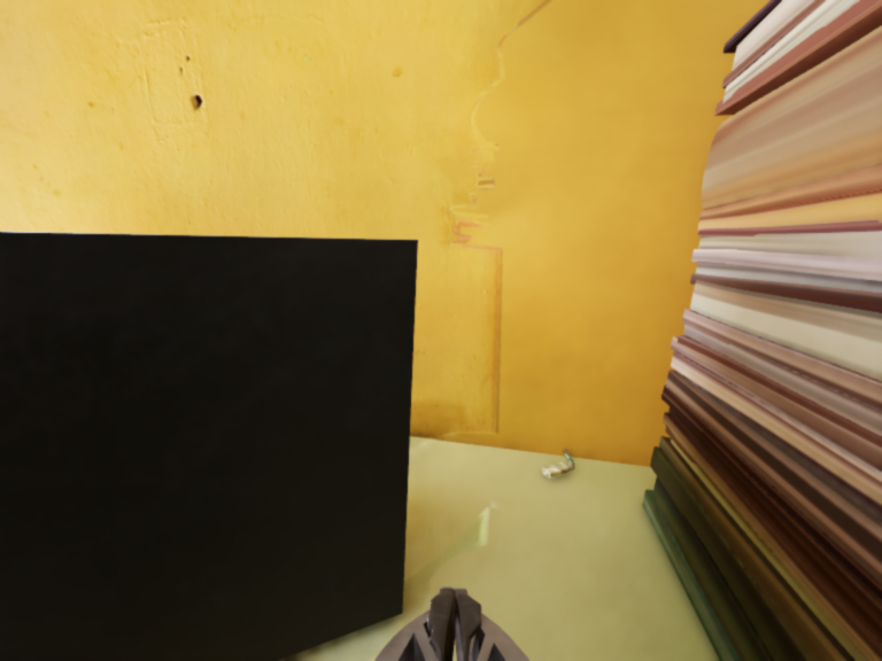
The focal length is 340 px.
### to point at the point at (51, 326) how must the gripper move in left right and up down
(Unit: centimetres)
22.0 to the left, 10.0 up

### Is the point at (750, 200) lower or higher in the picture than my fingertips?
higher

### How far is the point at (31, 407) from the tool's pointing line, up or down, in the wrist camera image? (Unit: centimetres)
5.3 up

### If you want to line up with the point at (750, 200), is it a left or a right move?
right

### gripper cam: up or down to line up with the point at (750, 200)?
up

